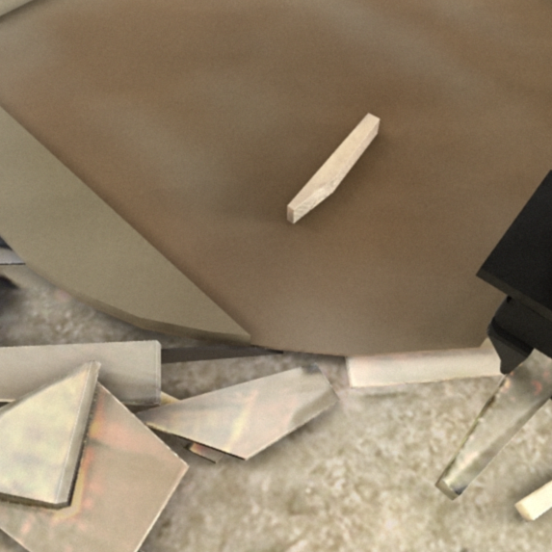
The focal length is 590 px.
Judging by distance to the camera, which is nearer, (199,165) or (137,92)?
(199,165)

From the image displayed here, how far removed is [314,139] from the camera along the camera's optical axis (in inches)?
18.61

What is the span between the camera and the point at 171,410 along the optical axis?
35.0cm

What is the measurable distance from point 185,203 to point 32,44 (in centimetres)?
23.7

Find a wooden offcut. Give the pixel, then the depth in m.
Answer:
(501, 425), 0.292 m

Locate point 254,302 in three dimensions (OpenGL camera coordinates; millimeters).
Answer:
(-14, -18, -392)

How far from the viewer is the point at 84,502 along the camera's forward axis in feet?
1.035

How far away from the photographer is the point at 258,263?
1.340 ft

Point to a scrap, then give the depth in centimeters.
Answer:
[540, 503], 32.7 centimeters

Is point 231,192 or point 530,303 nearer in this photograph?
point 530,303

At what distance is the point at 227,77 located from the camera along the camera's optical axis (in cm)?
51.0

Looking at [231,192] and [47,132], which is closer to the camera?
[231,192]

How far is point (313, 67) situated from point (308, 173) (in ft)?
0.404

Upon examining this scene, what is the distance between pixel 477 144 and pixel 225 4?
0.905ft

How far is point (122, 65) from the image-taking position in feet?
1.693

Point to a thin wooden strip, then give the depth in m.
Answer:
[296, 207], 0.415 m

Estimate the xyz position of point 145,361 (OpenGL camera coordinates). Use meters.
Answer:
(-0.078, -0.051, -0.348)

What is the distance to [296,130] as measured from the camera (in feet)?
1.567

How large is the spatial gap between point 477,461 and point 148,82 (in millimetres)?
397

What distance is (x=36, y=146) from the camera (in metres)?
0.446
